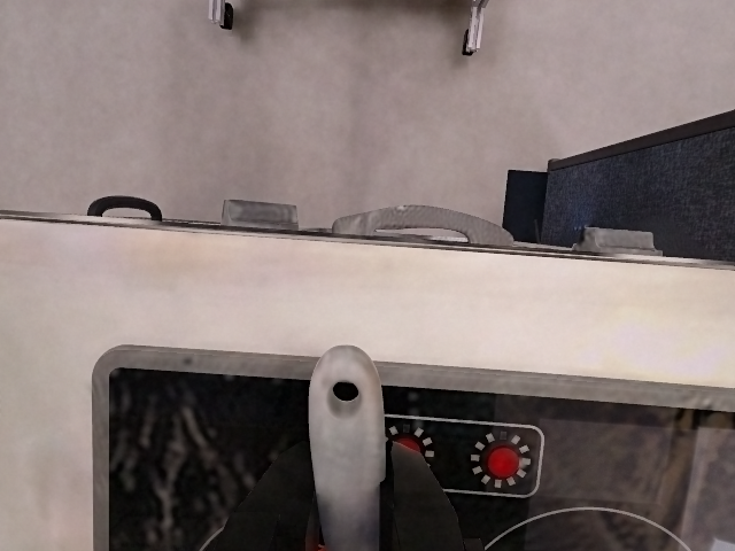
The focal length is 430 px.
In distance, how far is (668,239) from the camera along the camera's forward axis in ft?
1.664

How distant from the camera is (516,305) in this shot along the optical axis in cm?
16.2

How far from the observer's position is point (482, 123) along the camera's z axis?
2.659 ft

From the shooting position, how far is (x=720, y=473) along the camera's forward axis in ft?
0.540

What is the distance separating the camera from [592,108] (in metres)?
0.805

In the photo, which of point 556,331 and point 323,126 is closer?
point 556,331

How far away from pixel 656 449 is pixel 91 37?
102.1 cm

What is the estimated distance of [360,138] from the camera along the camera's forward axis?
0.816 m

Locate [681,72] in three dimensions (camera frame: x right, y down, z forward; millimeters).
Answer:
(578, -373, 796)

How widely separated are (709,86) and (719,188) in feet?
1.694

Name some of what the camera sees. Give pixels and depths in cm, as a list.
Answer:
- pan (343, 425): 10.6 cm

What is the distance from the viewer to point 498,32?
79.1 centimetres

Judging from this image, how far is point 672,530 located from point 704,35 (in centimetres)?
95.9

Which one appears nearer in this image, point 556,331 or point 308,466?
point 308,466

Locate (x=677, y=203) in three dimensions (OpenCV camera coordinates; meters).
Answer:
(0.356, -0.083, 0.498)

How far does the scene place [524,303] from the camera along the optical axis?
6.38 inches

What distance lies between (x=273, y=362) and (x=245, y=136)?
746 mm
